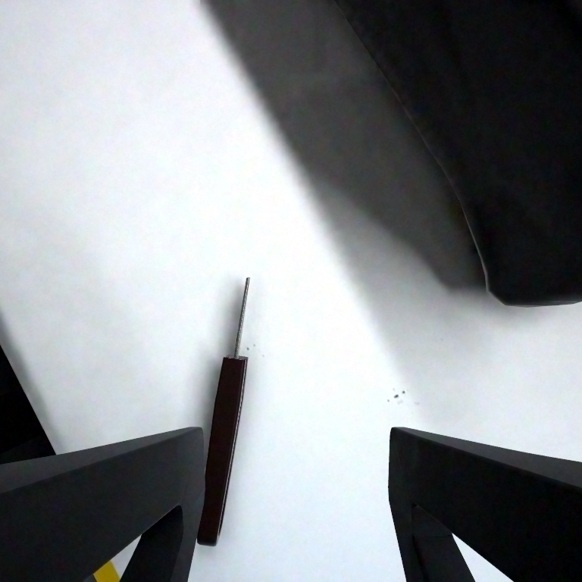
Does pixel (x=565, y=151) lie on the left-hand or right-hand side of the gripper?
Right.
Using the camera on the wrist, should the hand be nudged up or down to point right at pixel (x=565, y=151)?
Up.
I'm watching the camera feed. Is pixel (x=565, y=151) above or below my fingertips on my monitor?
Above.
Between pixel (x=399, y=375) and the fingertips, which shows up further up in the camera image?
Pixel (x=399, y=375).
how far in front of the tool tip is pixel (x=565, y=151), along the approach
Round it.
4 centimetres.
